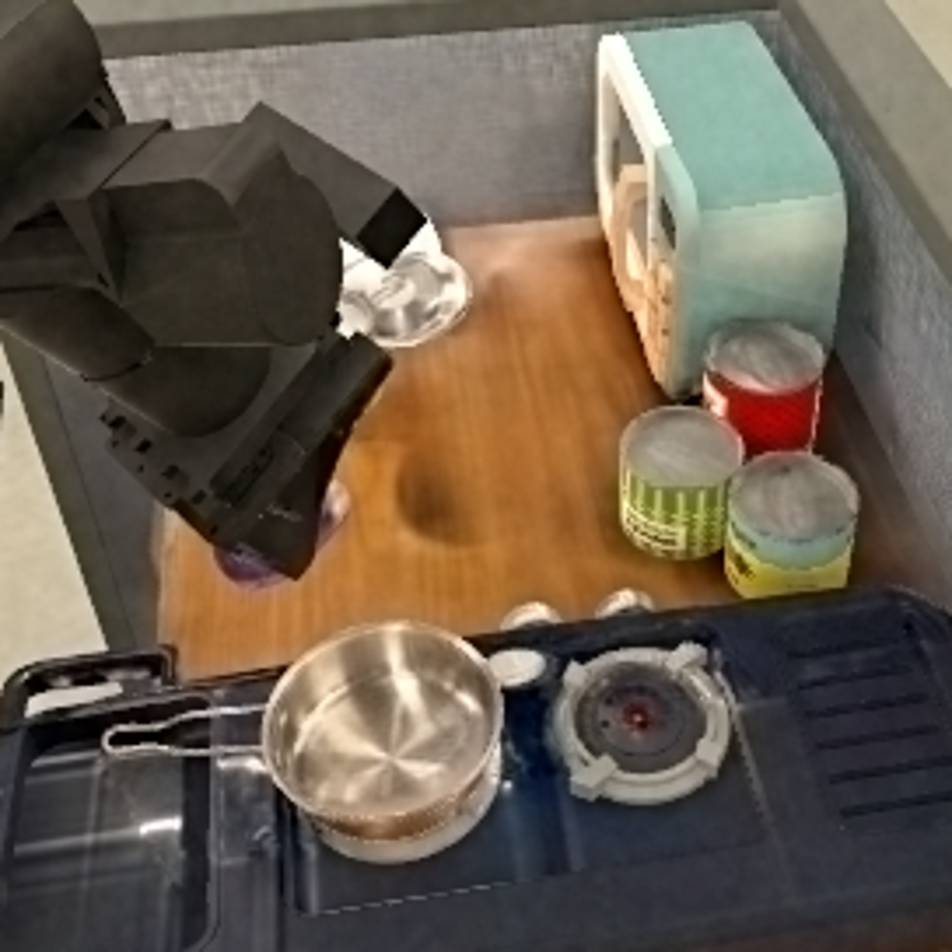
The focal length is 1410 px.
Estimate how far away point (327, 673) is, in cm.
60.3
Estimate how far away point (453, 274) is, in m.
0.918
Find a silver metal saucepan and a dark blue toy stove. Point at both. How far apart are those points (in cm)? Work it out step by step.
Silver metal saucepan: pixel (390, 743), depth ≈ 59.0 cm
Dark blue toy stove: pixel (579, 880), depth ≈ 54.9 cm
Offset in the image plane ≈ 8.9 cm
Depth offset = 59.0 − 54.9 = 4.1 cm
Straight-line distance = √(offset in the image plane² + depth offset²) = √(8.9² + 4.1²) = 9.8 cm
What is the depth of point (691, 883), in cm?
54.7
